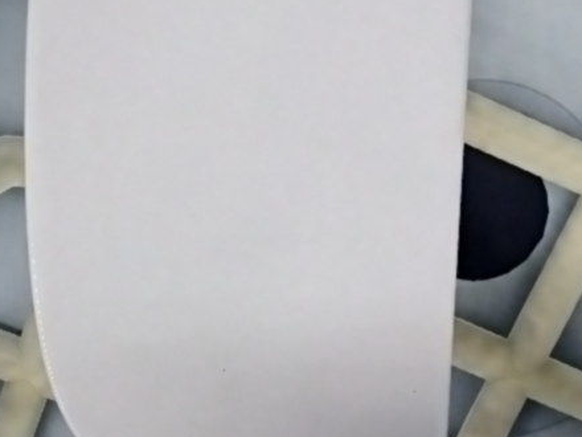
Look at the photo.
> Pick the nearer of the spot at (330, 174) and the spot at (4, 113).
the spot at (330, 174)
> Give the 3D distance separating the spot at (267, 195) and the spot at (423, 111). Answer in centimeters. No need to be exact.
around 1 cm
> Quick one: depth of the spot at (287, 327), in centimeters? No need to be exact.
around 7 cm
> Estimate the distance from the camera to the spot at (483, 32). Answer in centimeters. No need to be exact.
around 14 cm
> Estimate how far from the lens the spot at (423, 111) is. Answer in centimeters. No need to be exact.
around 7 cm
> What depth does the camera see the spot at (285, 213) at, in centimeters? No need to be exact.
around 7 cm
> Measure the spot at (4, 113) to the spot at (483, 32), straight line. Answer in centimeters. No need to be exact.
around 6 cm
